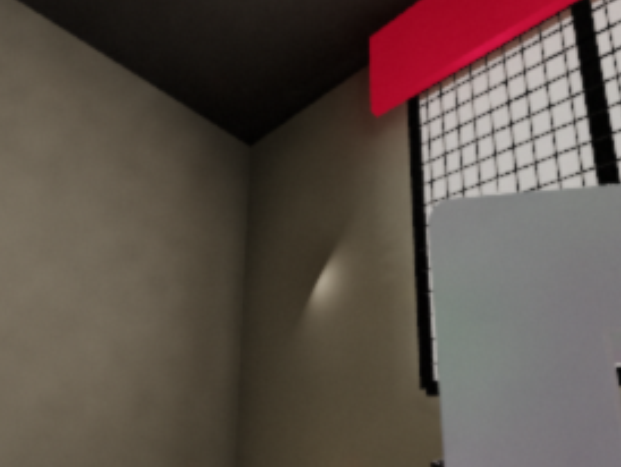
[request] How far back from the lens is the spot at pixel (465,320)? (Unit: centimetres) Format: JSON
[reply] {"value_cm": 12}
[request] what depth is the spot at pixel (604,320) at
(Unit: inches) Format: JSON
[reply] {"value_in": 5}
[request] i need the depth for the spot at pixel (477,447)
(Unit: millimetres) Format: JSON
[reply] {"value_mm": 105}
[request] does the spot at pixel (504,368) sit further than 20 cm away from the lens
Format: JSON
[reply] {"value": false}
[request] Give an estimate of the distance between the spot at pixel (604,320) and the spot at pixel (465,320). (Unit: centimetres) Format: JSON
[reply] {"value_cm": 4}
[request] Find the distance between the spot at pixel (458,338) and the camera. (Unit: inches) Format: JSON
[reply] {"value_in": 5}
